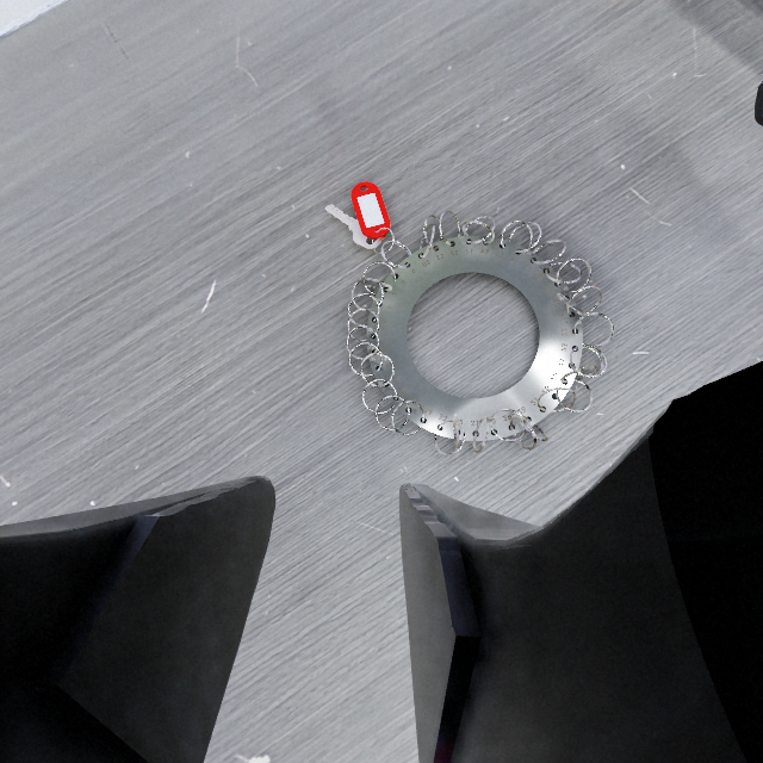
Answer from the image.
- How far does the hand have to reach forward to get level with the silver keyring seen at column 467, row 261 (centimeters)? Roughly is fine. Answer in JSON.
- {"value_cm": 21}
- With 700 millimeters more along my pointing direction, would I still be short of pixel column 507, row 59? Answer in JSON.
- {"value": false}
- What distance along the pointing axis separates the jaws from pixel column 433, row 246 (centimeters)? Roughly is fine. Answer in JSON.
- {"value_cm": 22}
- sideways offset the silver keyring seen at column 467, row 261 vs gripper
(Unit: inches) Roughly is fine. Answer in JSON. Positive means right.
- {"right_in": 3}
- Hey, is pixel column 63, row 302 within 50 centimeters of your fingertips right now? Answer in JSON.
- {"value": true}
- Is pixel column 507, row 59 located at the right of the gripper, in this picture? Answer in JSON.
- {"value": true}
